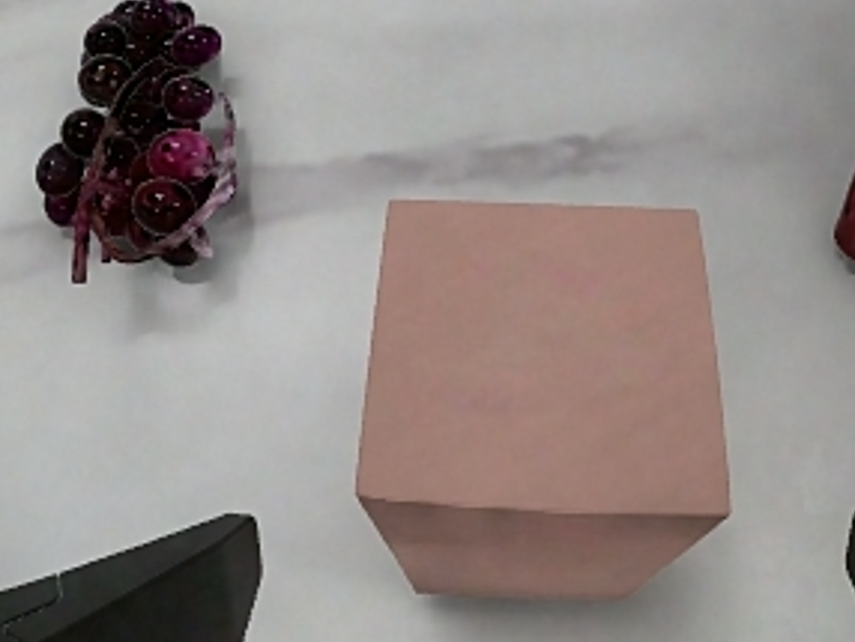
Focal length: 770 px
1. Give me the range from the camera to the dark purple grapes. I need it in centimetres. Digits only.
28
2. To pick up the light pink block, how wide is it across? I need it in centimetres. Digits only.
6
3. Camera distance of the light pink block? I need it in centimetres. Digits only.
13
